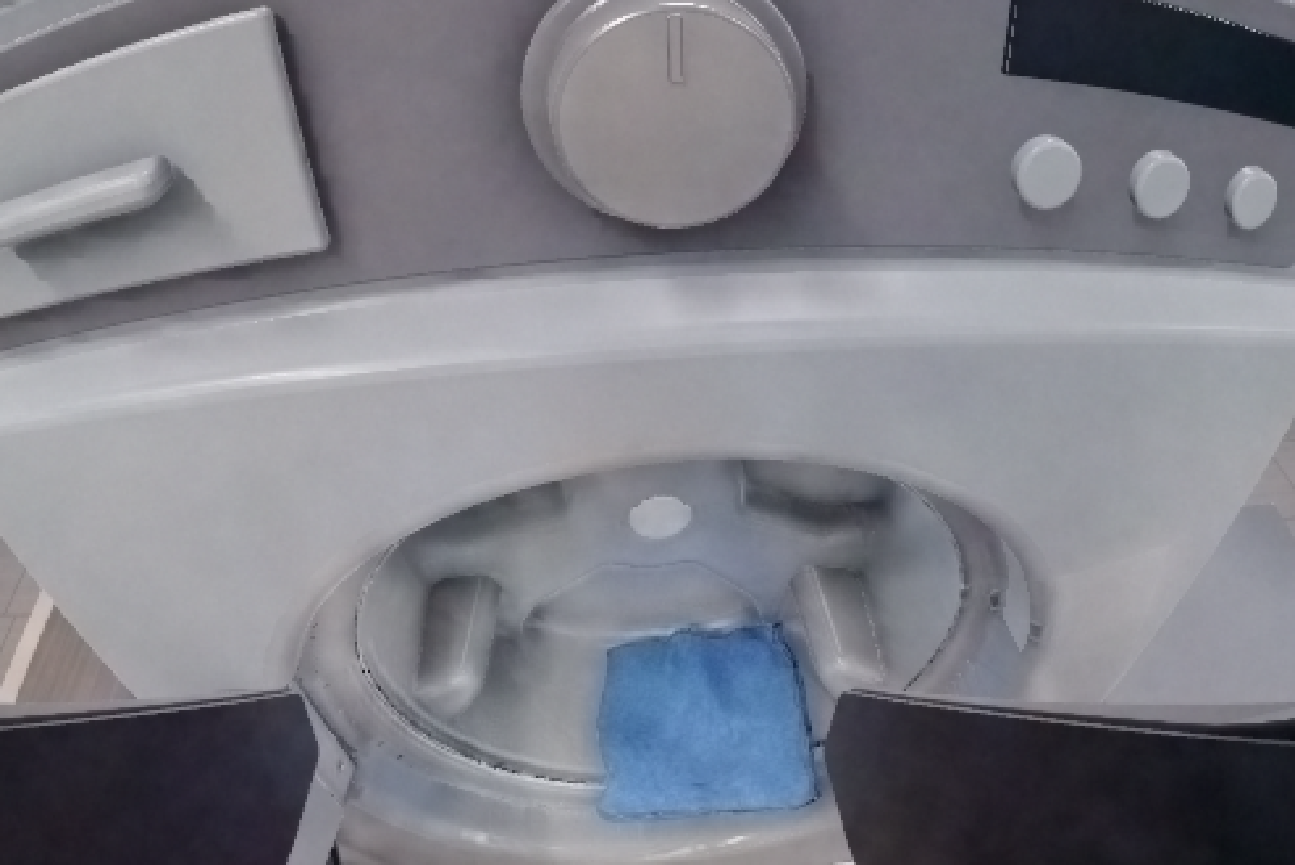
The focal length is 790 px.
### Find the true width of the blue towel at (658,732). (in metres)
0.102 m

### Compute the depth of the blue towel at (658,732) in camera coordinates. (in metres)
0.376 m

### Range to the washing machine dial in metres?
0.108 m

